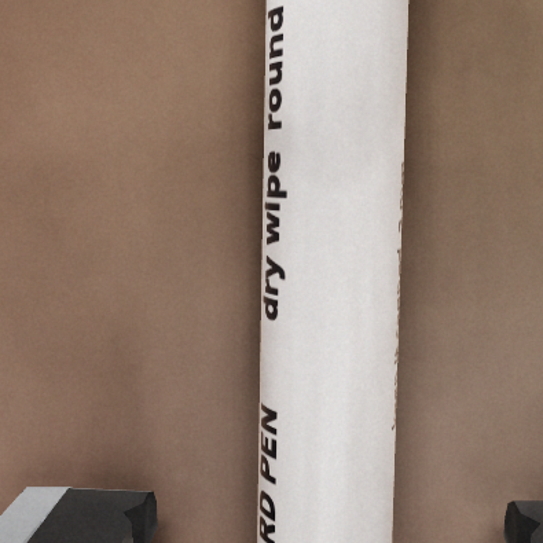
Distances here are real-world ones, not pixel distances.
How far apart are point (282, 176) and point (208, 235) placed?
0.018 m

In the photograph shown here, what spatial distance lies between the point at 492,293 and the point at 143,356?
44 millimetres

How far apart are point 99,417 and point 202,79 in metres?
0.044

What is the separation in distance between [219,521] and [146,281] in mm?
32

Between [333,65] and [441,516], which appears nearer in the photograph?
[333,65]

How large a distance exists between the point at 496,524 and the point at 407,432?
17 mm

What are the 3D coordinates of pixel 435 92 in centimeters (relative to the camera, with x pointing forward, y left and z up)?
(8.6, -1.9, 2.1)

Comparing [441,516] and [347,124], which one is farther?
[441,516]

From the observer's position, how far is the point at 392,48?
7.3cm

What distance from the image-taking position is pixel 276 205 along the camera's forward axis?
2.99 inches

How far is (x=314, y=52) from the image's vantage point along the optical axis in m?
0.072

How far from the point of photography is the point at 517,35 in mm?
84

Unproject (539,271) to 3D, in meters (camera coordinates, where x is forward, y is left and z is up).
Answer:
(0.088, -0.033, 0.000)

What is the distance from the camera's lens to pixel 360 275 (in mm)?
74

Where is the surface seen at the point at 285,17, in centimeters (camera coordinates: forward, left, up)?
(7.3, -0.1, 2.5)

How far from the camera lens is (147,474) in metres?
0.095

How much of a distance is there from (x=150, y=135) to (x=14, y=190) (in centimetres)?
1.8

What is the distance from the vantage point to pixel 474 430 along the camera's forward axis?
0.298ft

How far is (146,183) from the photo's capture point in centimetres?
9.0

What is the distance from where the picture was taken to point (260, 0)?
0.086m
